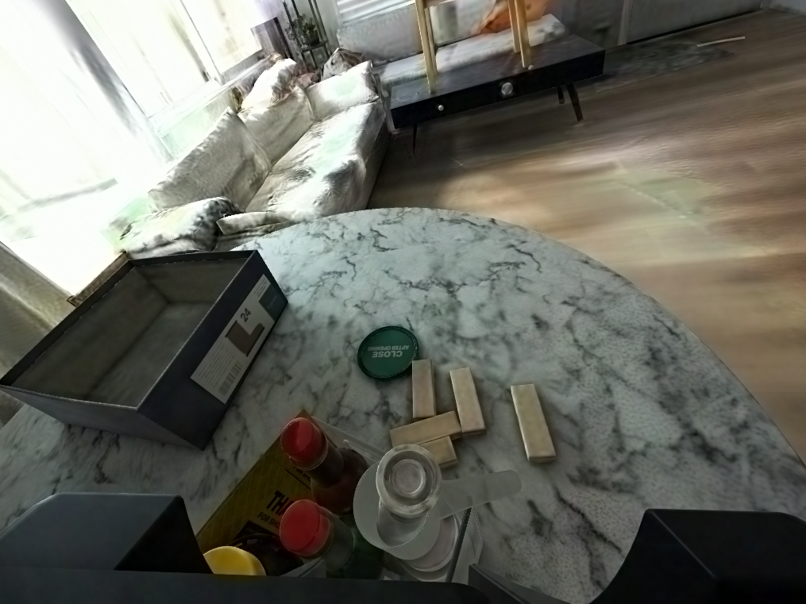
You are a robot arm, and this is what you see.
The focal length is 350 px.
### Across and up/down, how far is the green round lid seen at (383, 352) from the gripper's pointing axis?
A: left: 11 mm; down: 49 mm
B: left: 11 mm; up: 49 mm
A

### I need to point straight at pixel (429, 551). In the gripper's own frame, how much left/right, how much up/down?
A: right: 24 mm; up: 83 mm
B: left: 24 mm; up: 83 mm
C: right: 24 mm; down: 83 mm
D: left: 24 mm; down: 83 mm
C

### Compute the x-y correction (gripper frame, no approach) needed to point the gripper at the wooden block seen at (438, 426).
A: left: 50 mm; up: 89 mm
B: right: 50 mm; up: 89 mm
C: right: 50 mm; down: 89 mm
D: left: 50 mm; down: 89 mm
C

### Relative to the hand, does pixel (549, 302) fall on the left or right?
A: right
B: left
A

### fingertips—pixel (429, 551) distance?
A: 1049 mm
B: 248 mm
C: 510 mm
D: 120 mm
D

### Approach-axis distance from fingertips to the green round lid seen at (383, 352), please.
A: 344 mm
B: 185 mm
A

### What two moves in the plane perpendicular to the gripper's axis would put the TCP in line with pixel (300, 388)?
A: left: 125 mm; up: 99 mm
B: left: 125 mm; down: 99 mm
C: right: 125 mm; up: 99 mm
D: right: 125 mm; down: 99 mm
B

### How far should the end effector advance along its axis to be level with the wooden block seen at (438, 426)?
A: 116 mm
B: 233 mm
B

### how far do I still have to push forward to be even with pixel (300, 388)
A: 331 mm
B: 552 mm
A

